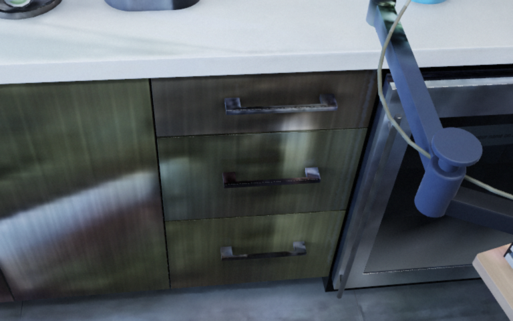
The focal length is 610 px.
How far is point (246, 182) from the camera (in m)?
1.26
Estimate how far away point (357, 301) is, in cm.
171.4
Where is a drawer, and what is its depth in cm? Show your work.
Position in the image: (259, 247)
Edge pixels: (168, 254), (337, 242)
Size in the image = √((337 - 168)² + (254 - 242)²) = 169 px
Actual size ≈ 42.3 cm
Depth = focal length · actual size / size in the image = 610 · 42.3 / 169 = 152.7 cm
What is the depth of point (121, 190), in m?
1.28
